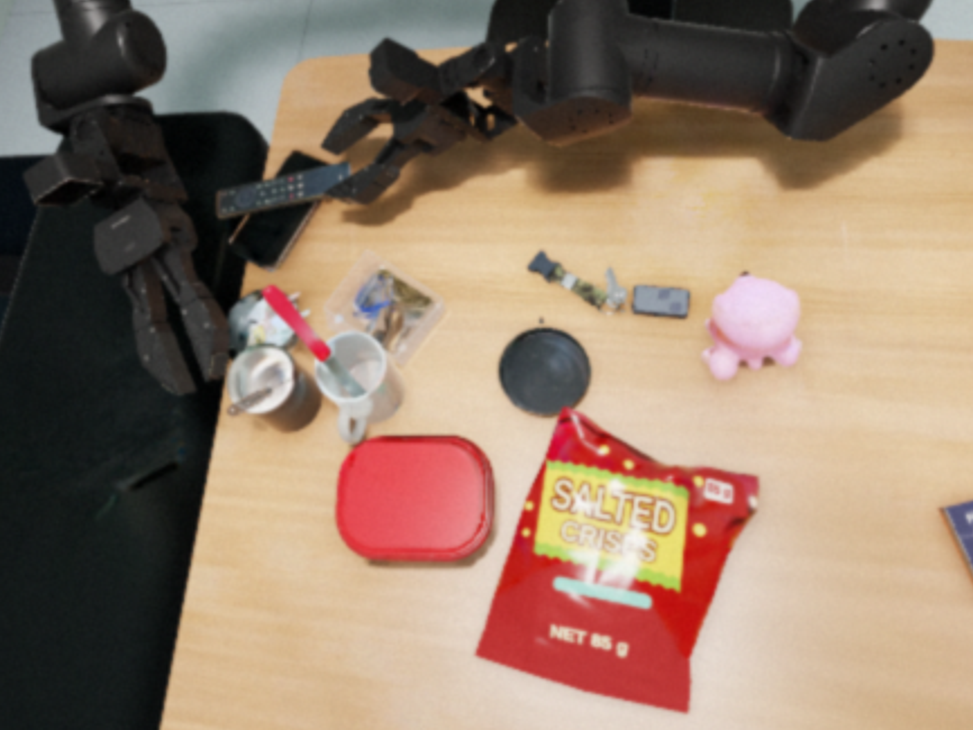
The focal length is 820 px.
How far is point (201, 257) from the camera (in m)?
1.121
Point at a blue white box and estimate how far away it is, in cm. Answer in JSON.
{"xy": [962, 519], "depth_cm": 74.5}
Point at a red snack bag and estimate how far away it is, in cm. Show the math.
Pixel: (574, 596)
Endpoints: (579, 689), (656, 460)
Apparent size = sqrt((656 - 579)^2 + (689 - 460)^2) = 242 px
Real size ≈ 22.4 cm
Distance = focal length * real size / apparent size = 820 * 22.4 / 242 = 75.9 cm
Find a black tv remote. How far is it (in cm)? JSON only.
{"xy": [302, 192], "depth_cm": 104.2}
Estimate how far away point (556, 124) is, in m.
0.772
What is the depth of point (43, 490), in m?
1.031
